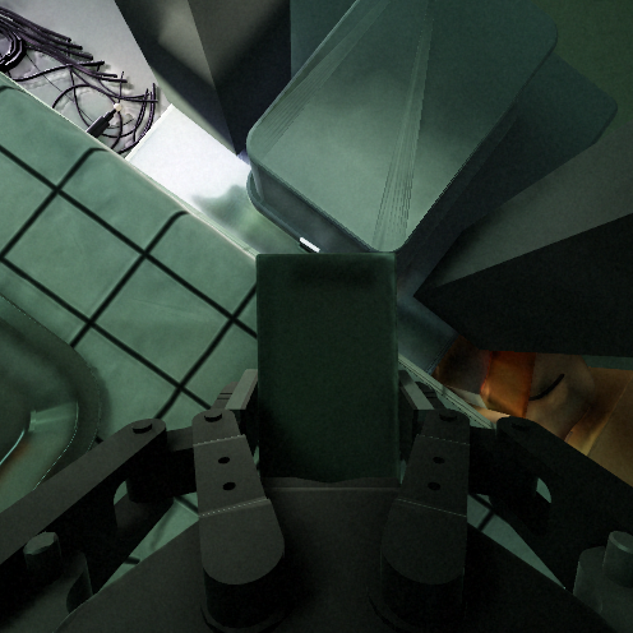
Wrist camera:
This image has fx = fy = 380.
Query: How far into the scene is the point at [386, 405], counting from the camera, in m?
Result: 0.132 m
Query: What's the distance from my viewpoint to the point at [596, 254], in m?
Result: 0.258 m
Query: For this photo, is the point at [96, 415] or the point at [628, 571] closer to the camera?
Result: The point at [628, 571]
